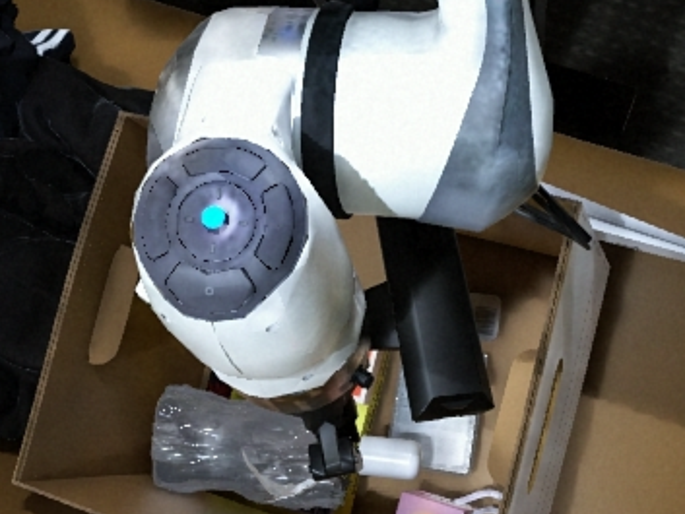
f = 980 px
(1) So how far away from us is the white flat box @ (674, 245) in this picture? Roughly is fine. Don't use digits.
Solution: Seventy-five centimetres
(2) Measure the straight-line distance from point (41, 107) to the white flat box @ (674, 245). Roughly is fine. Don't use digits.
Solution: Sixty-one centimetres
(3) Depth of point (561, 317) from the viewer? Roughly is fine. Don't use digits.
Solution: Sixty-nine centimetres
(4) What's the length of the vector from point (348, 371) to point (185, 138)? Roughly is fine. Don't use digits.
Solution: Sixteen centimetres
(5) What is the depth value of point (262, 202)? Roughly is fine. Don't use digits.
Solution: Thirty-eight centimetres
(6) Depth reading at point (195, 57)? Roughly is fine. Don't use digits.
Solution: Forty-four centimetres
